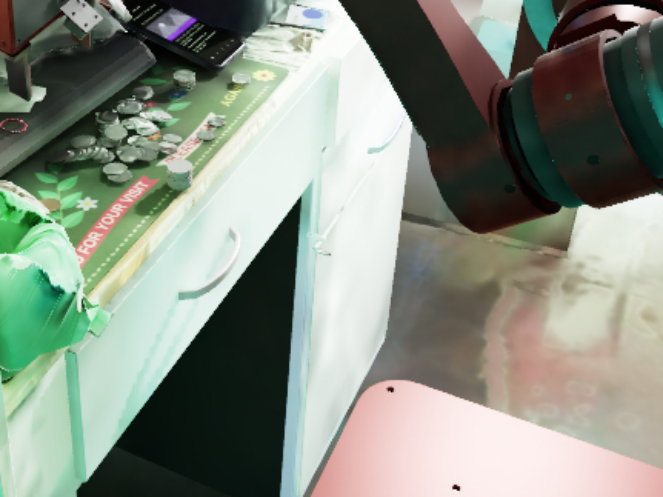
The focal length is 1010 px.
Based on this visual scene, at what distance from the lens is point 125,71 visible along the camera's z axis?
3.756 ft

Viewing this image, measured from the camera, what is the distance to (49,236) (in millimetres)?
761

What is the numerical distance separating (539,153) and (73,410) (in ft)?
1.688

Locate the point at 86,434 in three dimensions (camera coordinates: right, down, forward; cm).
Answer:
(-22.3, 16.7, 92.0)

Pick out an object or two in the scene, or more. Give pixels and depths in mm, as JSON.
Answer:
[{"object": "black smartphone", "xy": [211, 54], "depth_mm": 1196}, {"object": "green plastic bag", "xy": [37, 294], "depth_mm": 732}]

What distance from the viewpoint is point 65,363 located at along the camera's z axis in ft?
2.828

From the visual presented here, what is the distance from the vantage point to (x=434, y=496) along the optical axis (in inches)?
59.66

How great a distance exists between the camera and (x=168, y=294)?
1004 millimetres

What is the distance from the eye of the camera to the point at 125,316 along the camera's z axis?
3.024 feet

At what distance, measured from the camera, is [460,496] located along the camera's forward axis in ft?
4.988

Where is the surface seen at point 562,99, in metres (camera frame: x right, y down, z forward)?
(0.121, -0.080, 0.547)

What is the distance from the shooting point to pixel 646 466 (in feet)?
5.245
